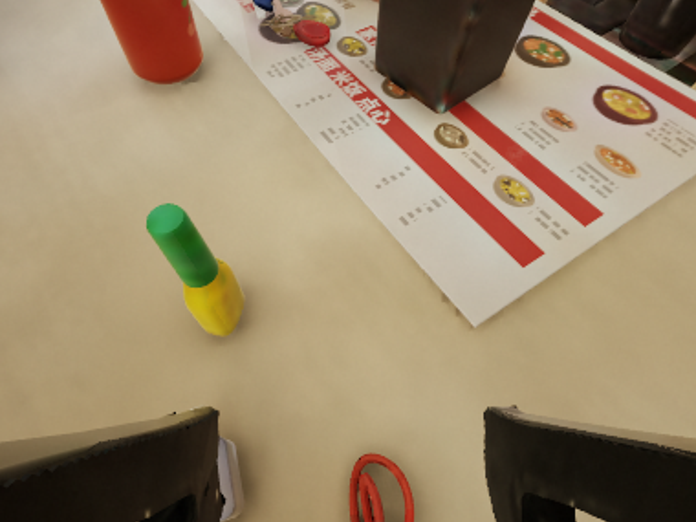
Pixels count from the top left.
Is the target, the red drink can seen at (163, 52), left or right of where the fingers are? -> Left.
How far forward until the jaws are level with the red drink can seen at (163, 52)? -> 10.2 in.
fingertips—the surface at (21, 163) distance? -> 13.5 in.
